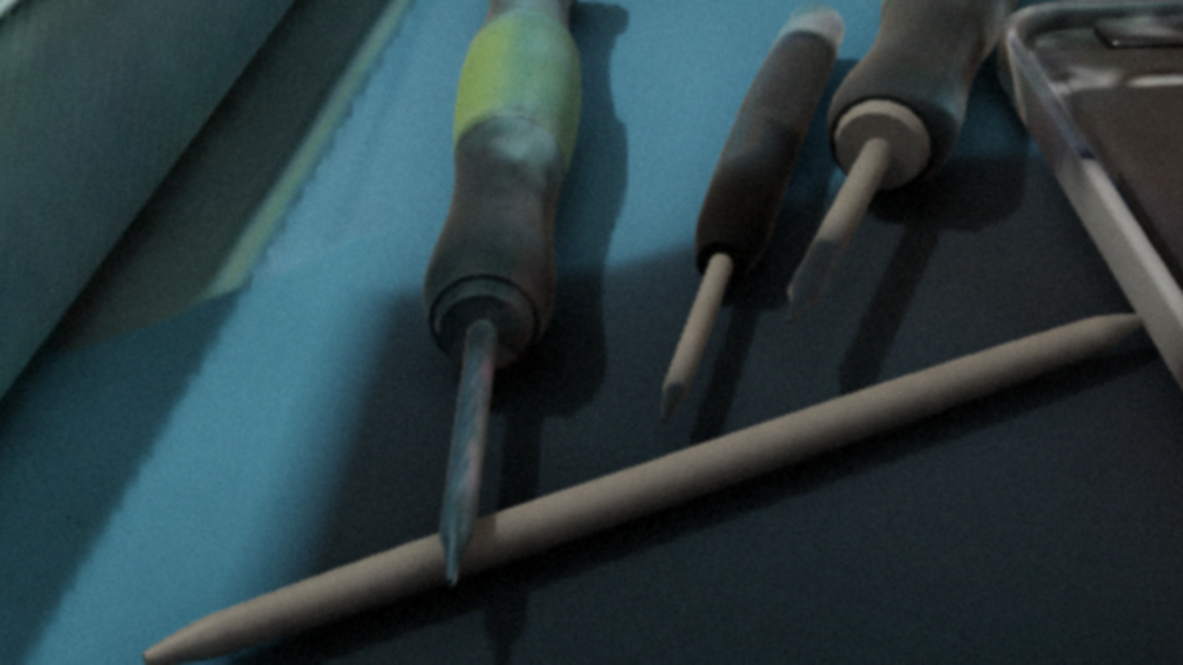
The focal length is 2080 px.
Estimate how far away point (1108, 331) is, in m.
0.198
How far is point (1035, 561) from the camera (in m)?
0.172
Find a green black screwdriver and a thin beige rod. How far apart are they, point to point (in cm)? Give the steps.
Green black screwdriver: at (529, 31), depth ≈ 24.1 cm
Thin beige rod: at (837, 425), depth ≈ 18.4 cm
Gap in the image plane ≈ 4.8 cm
Depth gap = 24.1 − 18.4 = 5.7 cm
Straight-line distance = √(gap in the image plane² + depth gap²) = √(4.8² + 5.7²) = 7.5 cm
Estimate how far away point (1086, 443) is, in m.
0.188
